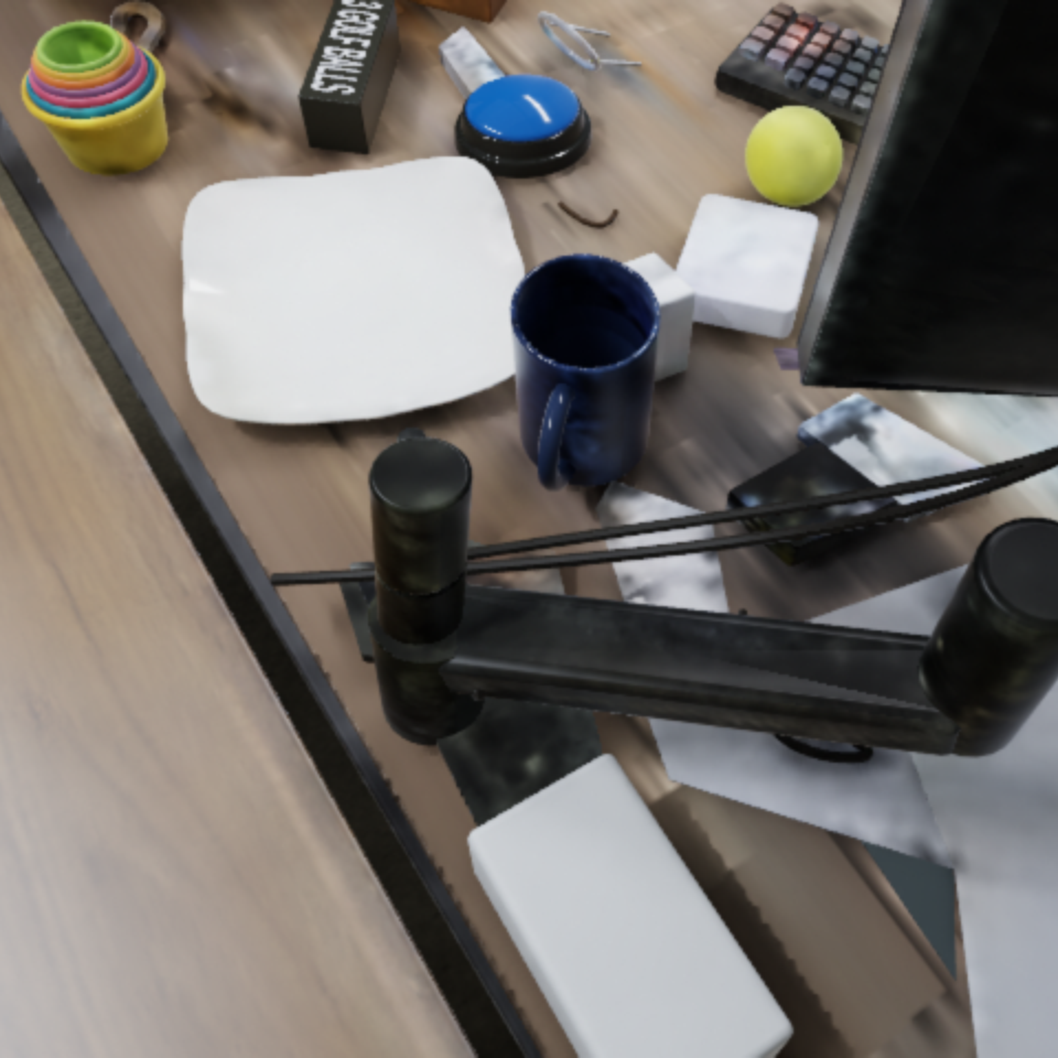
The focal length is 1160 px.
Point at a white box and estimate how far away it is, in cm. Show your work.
Location: (633, 990)
Edge pixels: (544, 995), (702, 890)
Size in the image = √((702 − 544)² + (995 − 890)²) = 190 px
True size ≈ 7.7 cm
Depth = focal length × true size / size in the image = 1160 × 7.7 / 190 = 47.0 cm
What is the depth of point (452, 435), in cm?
66.7
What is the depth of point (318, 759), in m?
1.41
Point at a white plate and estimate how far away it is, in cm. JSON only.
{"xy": [366, 318], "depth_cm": 70.6}
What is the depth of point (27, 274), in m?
0.65
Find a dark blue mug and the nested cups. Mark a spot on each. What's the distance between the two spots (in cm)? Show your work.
Dark blue mug: at (609, 320), depth ≈ 64.2 cm
Nested cups: at (73, 95), depth ≈ 71.6 cm
Difference in the image plane ≈ 36.7 cm
Depth difference = 71.6 − 64.2 = 7.4 cm
Total distance = √(difference in the image plane² + depth difference²) = √(36.7² + 7.4²) = 37.4 cm
